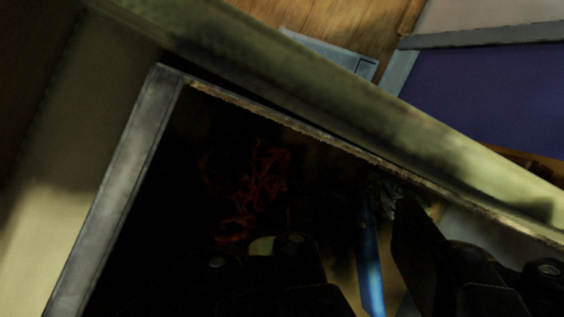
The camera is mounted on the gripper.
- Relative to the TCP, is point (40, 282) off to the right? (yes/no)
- no
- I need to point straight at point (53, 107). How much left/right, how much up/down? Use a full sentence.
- Aiming the tool tip at point (53, 107) without moving forward requires 10.6 cm to the left and 3.8 cm up.
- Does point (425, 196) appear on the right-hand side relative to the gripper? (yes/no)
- yes
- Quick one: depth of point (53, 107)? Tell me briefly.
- The range from the camera to point (53, 107) is 17.0 cm.
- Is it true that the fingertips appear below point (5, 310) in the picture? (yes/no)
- No.
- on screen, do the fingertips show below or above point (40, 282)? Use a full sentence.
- The fingertips appear above point (40, 282) in the photo.
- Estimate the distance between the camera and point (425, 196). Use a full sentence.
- By my estimate, point (425, 196) is 21.2 cm from the camera.
